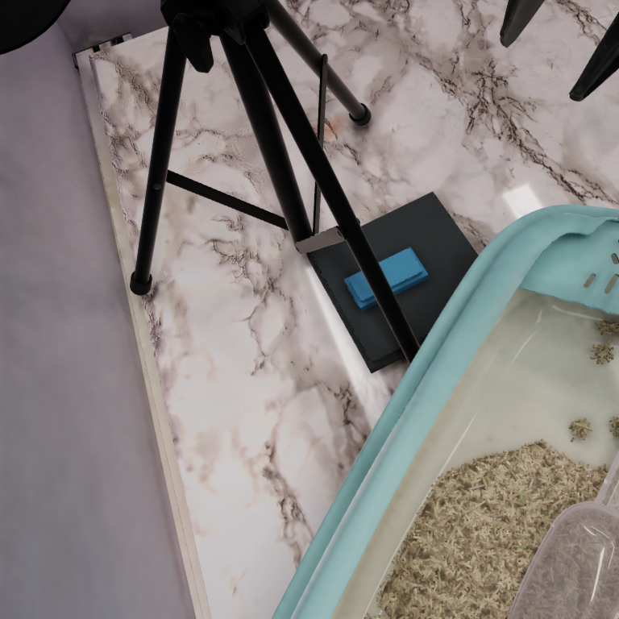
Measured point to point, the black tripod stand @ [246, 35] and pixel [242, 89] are 65 mm apart.
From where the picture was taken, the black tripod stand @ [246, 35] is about 397 mm away.
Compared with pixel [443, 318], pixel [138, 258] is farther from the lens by 129 mm.
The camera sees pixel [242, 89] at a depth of 460 mm.
